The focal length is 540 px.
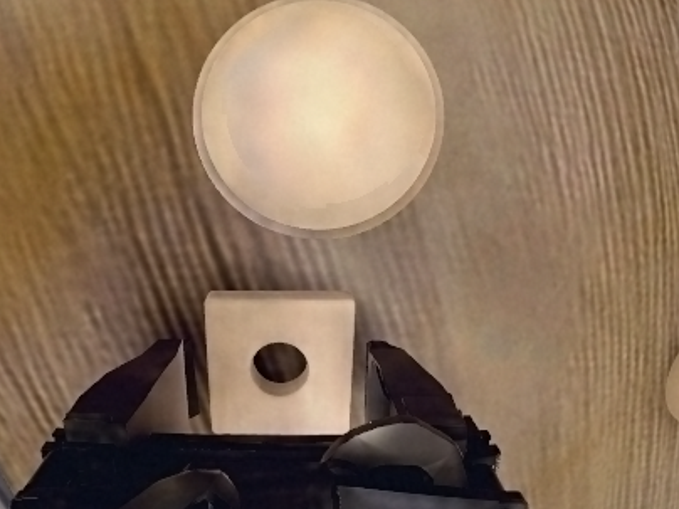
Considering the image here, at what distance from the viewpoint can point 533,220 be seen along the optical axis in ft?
0.526

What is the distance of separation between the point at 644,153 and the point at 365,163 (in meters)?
0.127

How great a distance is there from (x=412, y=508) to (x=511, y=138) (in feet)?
0.363

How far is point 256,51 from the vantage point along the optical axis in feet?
0.252

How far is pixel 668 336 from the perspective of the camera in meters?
0.173

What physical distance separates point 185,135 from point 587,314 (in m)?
0.140

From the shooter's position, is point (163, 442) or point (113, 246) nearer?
point (163, 442)

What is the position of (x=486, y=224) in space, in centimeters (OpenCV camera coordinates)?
(4.4, -1.0, 15.9)

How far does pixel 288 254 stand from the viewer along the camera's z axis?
6.18 inches

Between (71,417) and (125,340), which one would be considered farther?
(125,340)

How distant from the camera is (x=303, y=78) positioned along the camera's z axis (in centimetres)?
7.4

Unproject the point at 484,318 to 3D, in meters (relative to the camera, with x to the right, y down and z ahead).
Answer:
(0.046, 0.020, 0.166)

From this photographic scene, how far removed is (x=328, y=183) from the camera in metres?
0.080

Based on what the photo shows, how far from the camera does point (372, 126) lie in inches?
3.03

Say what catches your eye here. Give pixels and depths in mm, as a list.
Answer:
- wooden ball [306, 79]: 74 mm
- wooden square block [298, 407]: 157 mm

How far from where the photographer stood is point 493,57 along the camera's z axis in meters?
0.149

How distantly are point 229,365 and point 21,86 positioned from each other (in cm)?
10.8

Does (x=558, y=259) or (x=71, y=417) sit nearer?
(x=71, y=417)
